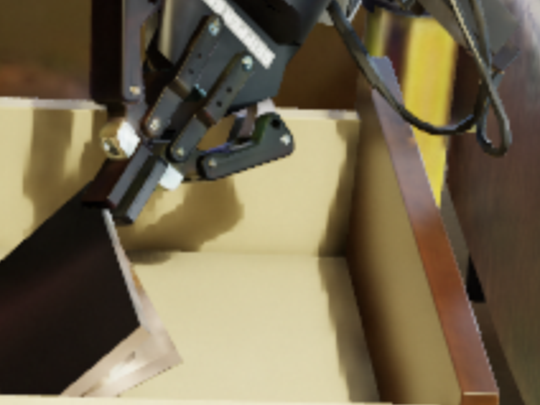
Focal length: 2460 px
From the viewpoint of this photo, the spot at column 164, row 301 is 4 feet away.
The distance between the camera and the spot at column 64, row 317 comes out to 4 feet.
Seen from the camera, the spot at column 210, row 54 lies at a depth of 4 feet.
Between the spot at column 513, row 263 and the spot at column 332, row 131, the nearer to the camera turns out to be the spot at column 332, row 131.
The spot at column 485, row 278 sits 10 feet from the camera.
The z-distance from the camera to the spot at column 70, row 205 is 4 feet.
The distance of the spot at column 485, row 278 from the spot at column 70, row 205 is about 6 feet.
